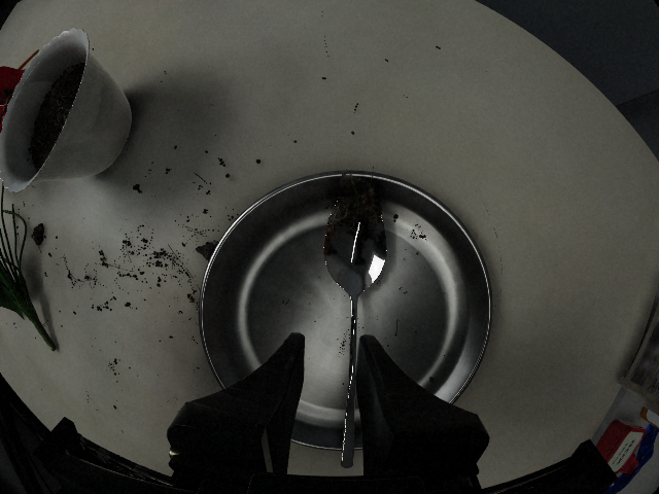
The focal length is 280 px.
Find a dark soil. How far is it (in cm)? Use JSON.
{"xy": [356, 193], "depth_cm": 16.4}
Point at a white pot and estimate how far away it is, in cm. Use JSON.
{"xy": [104, 138], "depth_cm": 14.6}
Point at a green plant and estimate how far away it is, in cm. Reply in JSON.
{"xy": [14, 293], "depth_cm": 15.5}
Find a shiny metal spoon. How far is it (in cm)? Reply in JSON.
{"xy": [361, 260], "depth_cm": 18.1}
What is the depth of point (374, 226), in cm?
17.5
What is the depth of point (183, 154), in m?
0.183
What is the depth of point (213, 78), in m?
0.180
